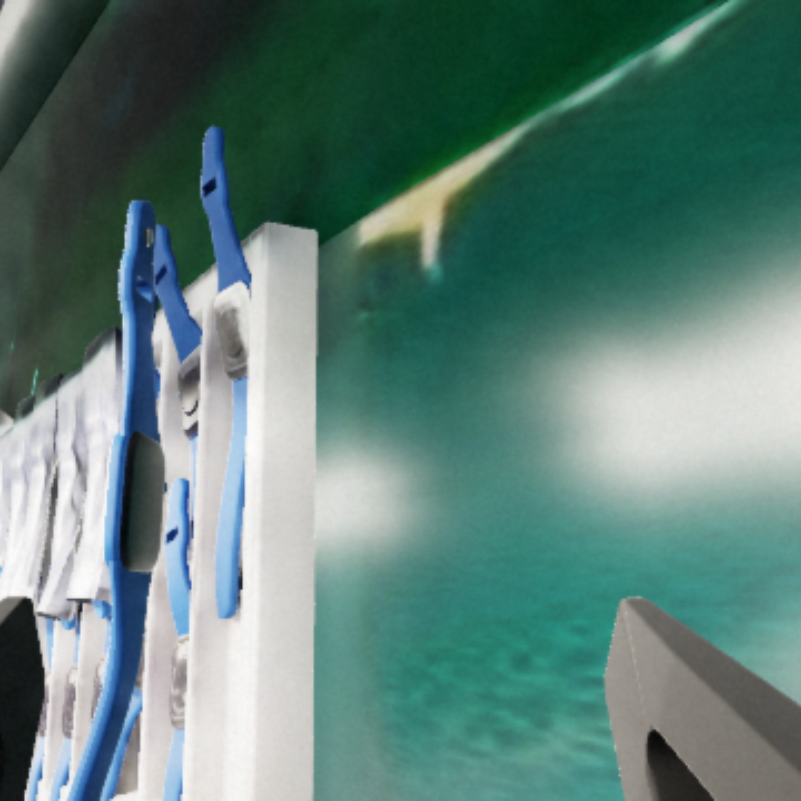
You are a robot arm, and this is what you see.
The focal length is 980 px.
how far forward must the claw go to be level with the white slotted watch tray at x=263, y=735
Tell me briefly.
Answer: The white slotted watch tray at x=263, y=735: 21.0 centimeters.
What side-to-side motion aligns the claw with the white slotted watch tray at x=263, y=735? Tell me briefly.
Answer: Roughly 3.1 centimeters to the left.
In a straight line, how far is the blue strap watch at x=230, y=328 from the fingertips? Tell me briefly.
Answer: Close to 39.6 centimeters.
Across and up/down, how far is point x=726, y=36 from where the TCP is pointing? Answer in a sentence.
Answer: The offset is 12.0 centimeters to the right and 3.2 centimeters up.
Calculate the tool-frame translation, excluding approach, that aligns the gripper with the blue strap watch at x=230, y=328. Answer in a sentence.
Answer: The in-plane displacement from the gripper axis to the blue strap watch at x=230, y=328 amounts to 5.2 centimeters to the left and 13.2 centimeters down.
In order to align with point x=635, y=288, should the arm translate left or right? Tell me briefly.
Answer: My answer: right.
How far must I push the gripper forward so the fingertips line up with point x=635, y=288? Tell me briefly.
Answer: 19.8 centimeters more.
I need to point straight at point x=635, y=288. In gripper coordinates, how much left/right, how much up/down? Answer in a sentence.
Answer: The alignment correction needed for point x=635, y=288 in the tool frame is 9.6 centimeters to the right and 4.0 centimeters down.
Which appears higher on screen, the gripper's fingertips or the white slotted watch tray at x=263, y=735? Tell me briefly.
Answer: The gripper's fingertips are higher in the camera image.
